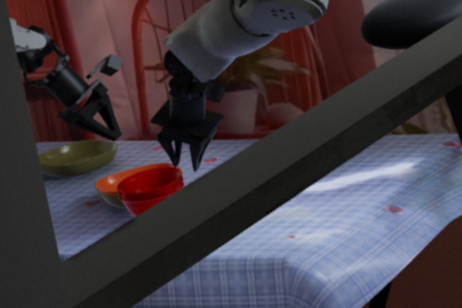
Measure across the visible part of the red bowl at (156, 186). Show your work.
True size ≈ 10.8 cm
Opposite edges: (117, 189), (181, 176)
Size in pixels = √((181 − 117)² + (189 − 176)²) = 65 px
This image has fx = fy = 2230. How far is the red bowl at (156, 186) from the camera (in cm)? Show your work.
Distance from the camera = focal length × true size / size in pixels = 2230 × 10.8 / 65 = 370.5 cm
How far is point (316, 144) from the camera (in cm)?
207.3
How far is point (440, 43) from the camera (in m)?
2.38
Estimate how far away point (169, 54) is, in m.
3.56
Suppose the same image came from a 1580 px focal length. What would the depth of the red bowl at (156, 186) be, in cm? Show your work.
Distance from the camera = focal length × true size / size in pixels = 1580 × 10.8 / 65 = 262.5 cm
